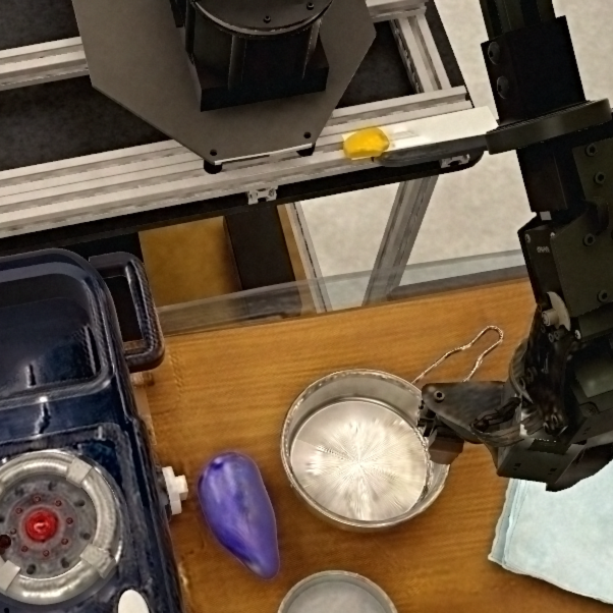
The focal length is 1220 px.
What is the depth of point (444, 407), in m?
0.597
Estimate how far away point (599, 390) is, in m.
0.510
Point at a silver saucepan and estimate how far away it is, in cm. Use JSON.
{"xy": [342, 478], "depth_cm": 73.2}
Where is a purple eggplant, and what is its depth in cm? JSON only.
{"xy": [225, 502], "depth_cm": 69.0}
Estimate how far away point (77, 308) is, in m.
0.767
